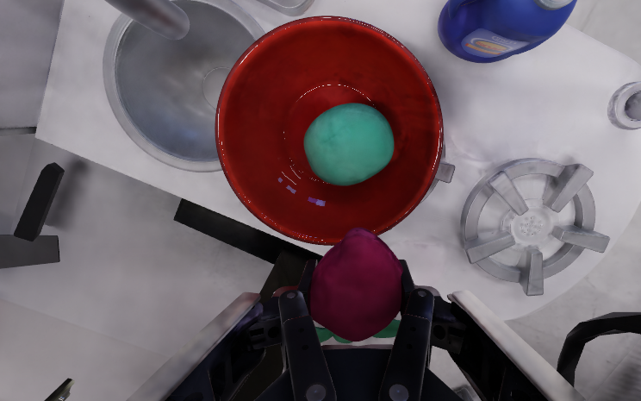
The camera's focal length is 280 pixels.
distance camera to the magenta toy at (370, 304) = 6 inches
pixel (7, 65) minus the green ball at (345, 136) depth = 3 inches
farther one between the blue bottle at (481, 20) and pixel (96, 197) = pixel (96, 197)
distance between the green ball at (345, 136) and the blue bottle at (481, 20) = 5 inches
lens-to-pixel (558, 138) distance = 9 inches
